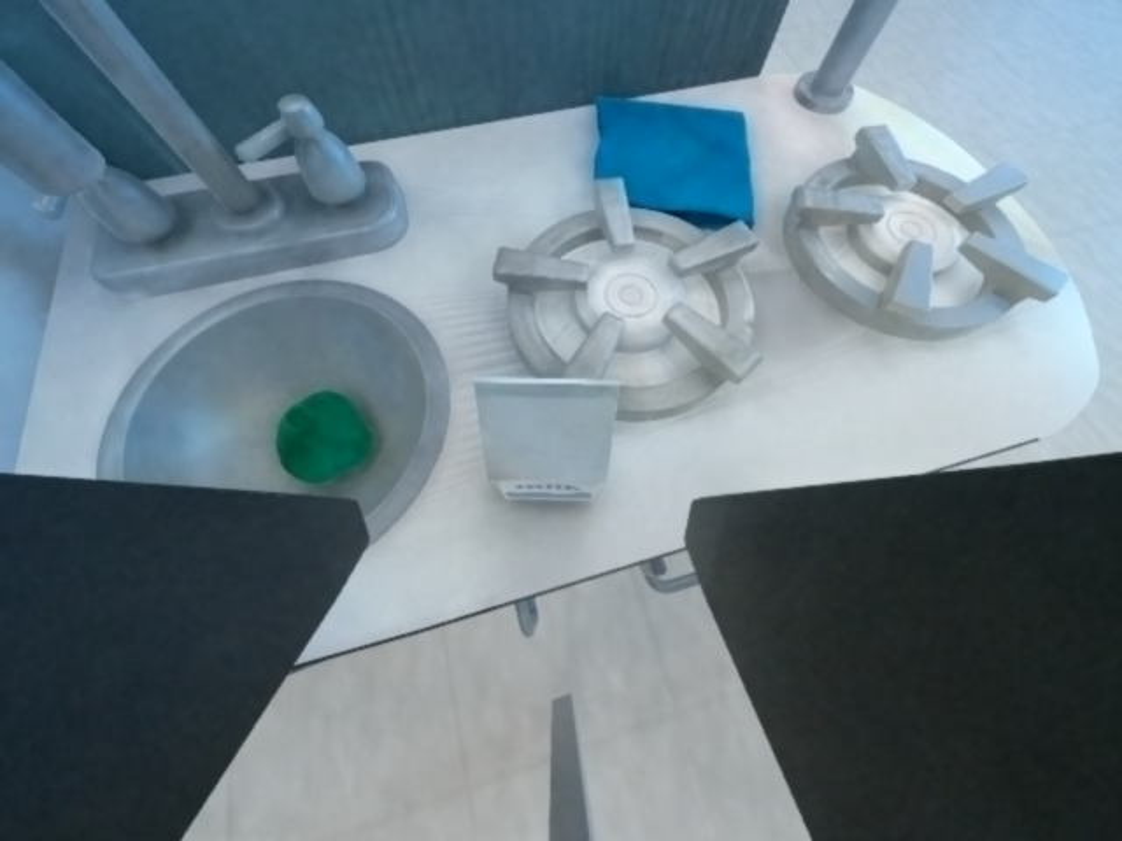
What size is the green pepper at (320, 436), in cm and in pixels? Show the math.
Physical size: about 4.7 cm
Edges: (302, 399), (339, 474)
Apparent size = sqrt((339 - 302)^2 + (474 - 399)^2) = 84 px
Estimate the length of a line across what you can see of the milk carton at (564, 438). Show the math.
Physical size: about 3.8 cm
Edges: (480, 437), (611, 440)
Apparent size = sqrt((611 - 480)^2 + (440 - 437)^2) = 131 px
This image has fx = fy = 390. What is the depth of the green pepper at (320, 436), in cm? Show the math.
Depth = focal length * physical size / apparent size = 390 * 4.7 / 84 = 21.8 cm
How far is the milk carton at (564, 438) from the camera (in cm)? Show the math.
Depth = focal length * physical size / apparent size = 390 * 3.8 / 131 = 11.3 cm
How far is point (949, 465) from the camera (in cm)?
18.4
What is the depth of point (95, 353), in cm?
19.8
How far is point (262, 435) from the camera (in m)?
0.233
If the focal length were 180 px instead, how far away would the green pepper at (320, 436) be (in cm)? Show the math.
Depth = focal length * physical size / apparent size = 180 * 4.7 / 84 = 10.1 cm
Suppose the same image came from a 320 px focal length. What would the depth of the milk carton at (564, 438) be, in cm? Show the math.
Depth = focal length * physical size / apparent size = 320 * 3.8 / 131 = 9.3 cm
